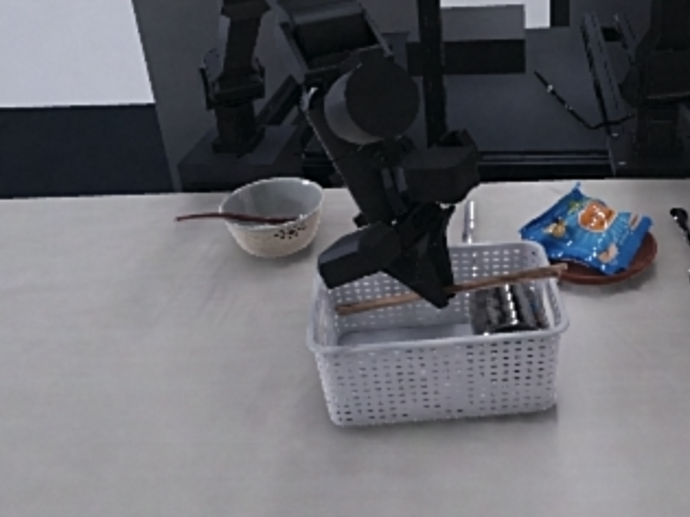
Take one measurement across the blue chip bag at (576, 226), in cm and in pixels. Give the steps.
Actual size ≈ 10.6 cm
Edge pixels: (545, 210), (632, 254)
Size in the image = √((632 - 545)² + (254 - 210)²) = 97 px
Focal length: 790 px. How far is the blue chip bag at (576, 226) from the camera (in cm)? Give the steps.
Distance from the camera = focal length · actual size / size in the image = 790 · 10.6 / 97 = 86.3 cm
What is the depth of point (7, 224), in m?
1.072
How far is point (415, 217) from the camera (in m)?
0.684
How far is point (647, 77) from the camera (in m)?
0.996
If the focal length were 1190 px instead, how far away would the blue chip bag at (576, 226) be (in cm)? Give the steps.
Distance from the camera = focal length · actual size / size in the image = 1190 · 10.6 / 97 = 130.0 cm
